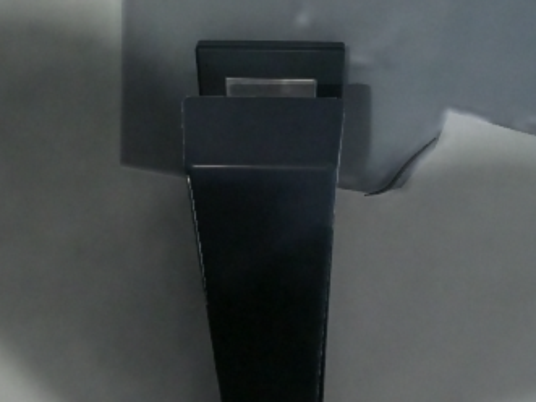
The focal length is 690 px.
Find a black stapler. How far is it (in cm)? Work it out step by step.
Pixel: (253, 284)
Edge pixels: (199, 266), (331, 266)
Size in the image = 331 - 199 = 132 px
Actual size ≈ 3.1 cm
Depth = focal length · actual size / size in the image = 690 · 3.1 / 132 = 16.2 cm
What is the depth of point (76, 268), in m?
0.231
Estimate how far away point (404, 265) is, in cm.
23.0
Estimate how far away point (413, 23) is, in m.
0.189
